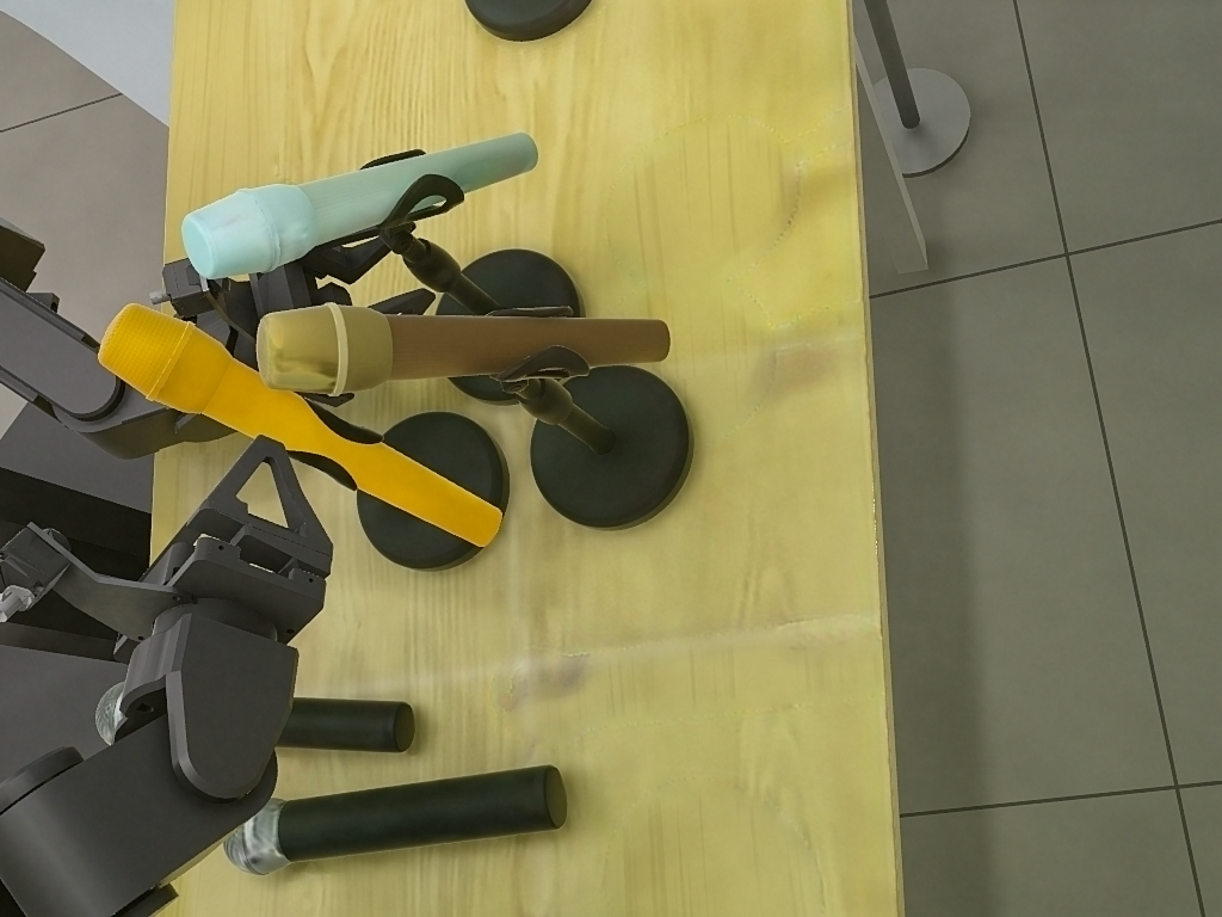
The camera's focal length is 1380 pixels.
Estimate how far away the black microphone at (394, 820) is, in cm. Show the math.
Real span ~ 3.9 cm
Edges: (389, 787), (399, 849)
Apparent span = sqrt((399 - 389)**2 + (849 - 787)**2) = 63 px
Distance = focal length * real span / apparent span = 1380 * 3.9 / 63 = 85.4 cm
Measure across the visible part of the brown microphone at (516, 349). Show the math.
Real span ~ 22.0 cm
Edges: (256, 349), (669, 349)
Apparent span = 669 - 256 = 413 px
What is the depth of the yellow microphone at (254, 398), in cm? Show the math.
Real span ~ 22.5 cm
Edges: (105, 332), (484, 500)
Apparent span = sqrt((484 - 105)**2 + (500 - 332)**2) = 415 px
Distance = focal length * real span / apparent span = 1380 * 22.5 / 415 = 74.8 cm
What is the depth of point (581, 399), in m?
0.90
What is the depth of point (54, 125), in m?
2.18
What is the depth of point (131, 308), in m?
0.71
